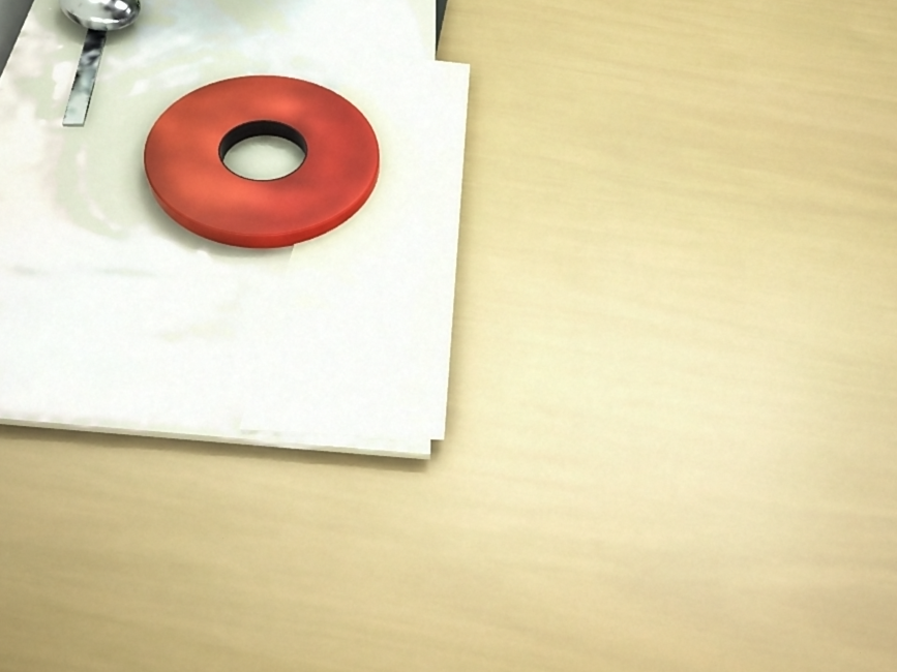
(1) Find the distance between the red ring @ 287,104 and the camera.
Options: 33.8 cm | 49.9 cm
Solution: 49.9 cm
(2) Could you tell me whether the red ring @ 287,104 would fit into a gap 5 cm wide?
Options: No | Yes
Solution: No
